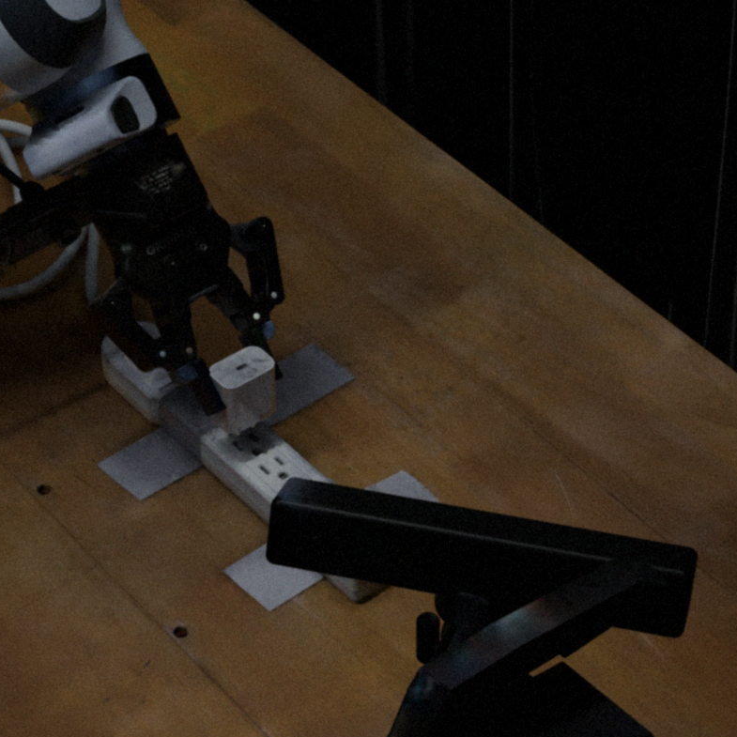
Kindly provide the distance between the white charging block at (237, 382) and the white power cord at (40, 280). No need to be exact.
approx. 26 centimeters

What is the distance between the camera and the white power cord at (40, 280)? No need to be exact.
approx. 178 centimeters

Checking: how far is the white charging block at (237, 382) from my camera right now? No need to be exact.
approx. 158 centimeters

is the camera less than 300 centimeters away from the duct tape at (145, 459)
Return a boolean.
true

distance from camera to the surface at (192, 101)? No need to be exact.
approx. 196 centimeters

